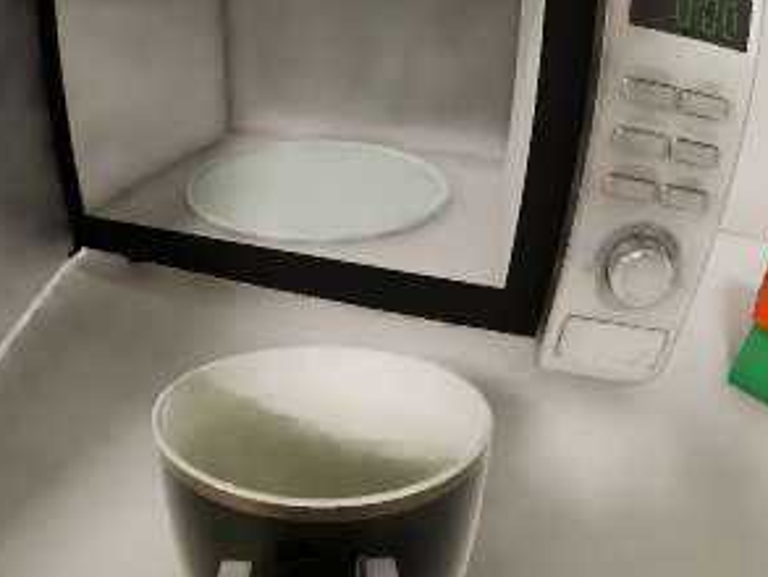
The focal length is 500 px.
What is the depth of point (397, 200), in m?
0.360
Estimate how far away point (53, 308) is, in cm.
33.1
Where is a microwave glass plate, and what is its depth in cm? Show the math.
Location: (349, 203)
Edges: (186, 190), (450, 190)
Size in pixels = 450 - 186 = 264 px
Actual size ~ 20.4 cm
Distance = focal length * actual size / size in pixels = 500 * 20.4 / 264 = 38.6 cm
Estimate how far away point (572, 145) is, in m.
0.217
